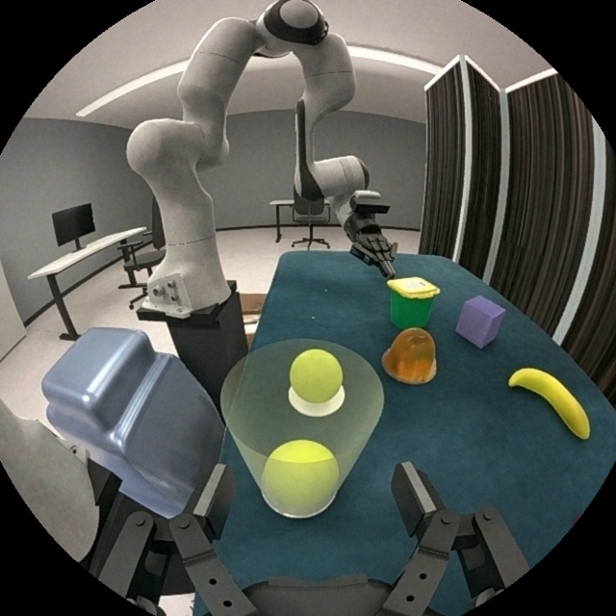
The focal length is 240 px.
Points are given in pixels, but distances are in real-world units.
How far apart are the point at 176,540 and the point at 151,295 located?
527 millimetres

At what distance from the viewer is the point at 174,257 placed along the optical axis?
0.409 meters

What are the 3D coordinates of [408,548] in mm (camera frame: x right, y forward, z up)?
(88, 117, -211)

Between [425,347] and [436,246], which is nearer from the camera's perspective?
[425,347]

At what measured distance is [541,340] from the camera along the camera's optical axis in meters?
0.357

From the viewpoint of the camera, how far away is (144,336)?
1.283 feet

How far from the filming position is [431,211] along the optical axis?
45.84 inches

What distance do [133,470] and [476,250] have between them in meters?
1.490

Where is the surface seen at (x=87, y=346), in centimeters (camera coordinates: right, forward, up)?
(-44.1, 32.2, -7.8)

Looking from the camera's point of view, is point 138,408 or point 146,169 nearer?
point 146,169

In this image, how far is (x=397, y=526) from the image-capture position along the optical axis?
0.139 m

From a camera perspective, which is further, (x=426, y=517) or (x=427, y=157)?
(x=427, y=157)

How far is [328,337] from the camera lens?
406 millimetres

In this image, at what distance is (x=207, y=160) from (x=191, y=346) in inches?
16.08

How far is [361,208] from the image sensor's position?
482 mm

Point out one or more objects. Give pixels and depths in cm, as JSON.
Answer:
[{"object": "yellow banana", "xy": [551, 390], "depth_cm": 21.1}, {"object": "transparent canister", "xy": [286, 385], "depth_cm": 15.0}, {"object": "orange snack cup", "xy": [409, 353], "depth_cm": 30.0}, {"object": "green box", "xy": [404, 308], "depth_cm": 39.6}, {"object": "purple block", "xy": [475, 321], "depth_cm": 36.1}]

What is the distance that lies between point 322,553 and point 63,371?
1.603ft

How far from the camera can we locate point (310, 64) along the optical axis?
11.42 inches
